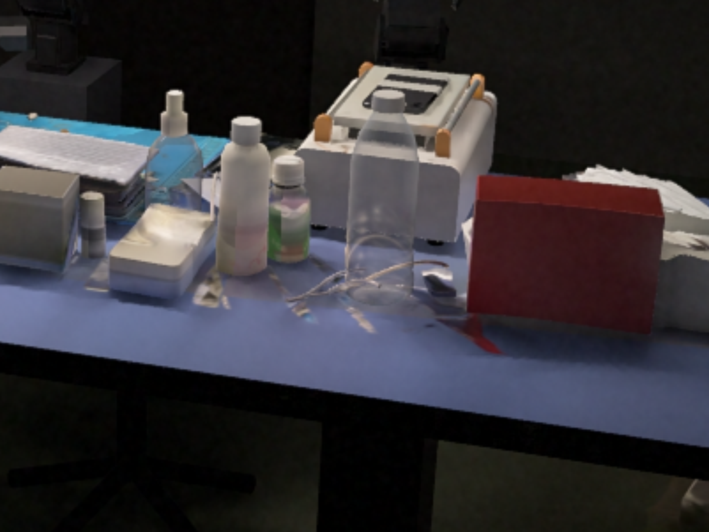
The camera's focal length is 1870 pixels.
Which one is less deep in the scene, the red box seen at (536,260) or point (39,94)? It's the red box seen at (536,260).
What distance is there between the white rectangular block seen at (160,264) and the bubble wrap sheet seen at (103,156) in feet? Somewhere around 0.8 ft.
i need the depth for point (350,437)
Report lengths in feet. Estimated at 8.3 ft.
